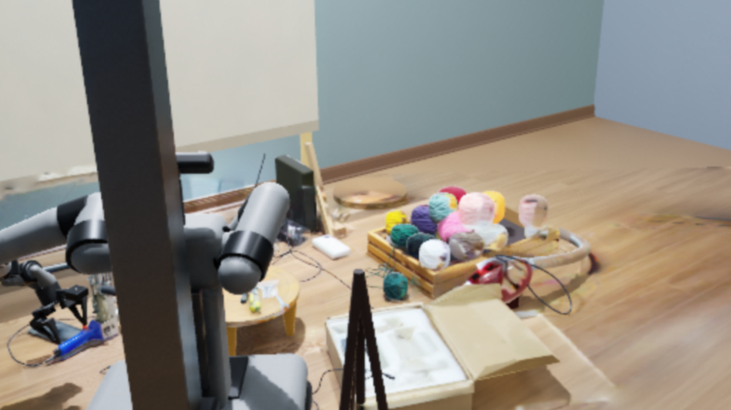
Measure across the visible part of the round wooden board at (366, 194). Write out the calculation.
Real span ≈ 34.0 cm
Endpoints: (333, 194), (407, 194)
Span in pixels = 407 - 333 = 74 px
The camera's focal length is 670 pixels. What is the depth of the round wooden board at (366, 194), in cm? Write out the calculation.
Depth = focal length · real span / span in pixels = 670 · 34.0 / 74 = 307.8 cm
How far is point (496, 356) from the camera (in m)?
1.802
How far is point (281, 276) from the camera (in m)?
2.110
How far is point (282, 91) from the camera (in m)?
2.630
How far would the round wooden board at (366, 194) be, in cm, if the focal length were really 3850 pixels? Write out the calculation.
Depth = focal length · real span / span in pixels = 3850 · 34.0 / 74 = 1768.9 cm
